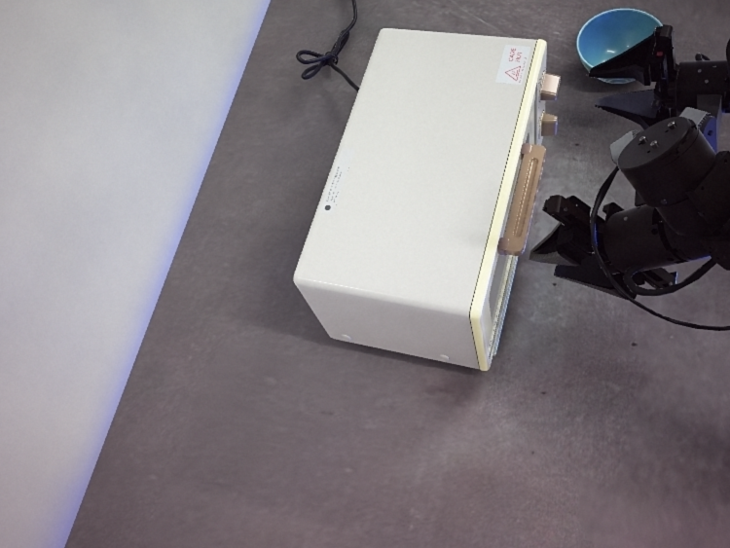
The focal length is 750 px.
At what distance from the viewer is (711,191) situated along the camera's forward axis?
0.568 m

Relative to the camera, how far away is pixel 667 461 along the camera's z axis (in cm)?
83.4

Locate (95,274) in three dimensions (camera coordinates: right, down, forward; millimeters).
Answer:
(-341, 0, 952)

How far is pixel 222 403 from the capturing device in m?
0.986

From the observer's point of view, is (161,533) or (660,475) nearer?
(660,475)

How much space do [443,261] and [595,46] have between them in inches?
19.78

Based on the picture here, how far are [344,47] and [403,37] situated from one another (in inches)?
12.59

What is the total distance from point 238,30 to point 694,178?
0.864 metres

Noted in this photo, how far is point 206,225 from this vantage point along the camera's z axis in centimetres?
112.1

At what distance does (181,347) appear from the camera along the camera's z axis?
3.401ft

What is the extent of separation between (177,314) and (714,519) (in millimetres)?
718

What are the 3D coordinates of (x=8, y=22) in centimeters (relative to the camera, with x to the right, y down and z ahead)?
(-36.6, -25.8, 77.1)

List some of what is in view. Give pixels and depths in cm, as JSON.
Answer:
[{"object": "white toaster oven", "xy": [472, 130], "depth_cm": 84.0}, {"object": "black power cord", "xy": [330, 60], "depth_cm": 117.2}]

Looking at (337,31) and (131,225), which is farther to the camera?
(337,31)

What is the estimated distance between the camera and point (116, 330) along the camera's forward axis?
3.302 feet

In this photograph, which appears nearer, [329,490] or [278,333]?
[329,490]

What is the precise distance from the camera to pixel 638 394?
0.874 metres

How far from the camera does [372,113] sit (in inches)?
34.61
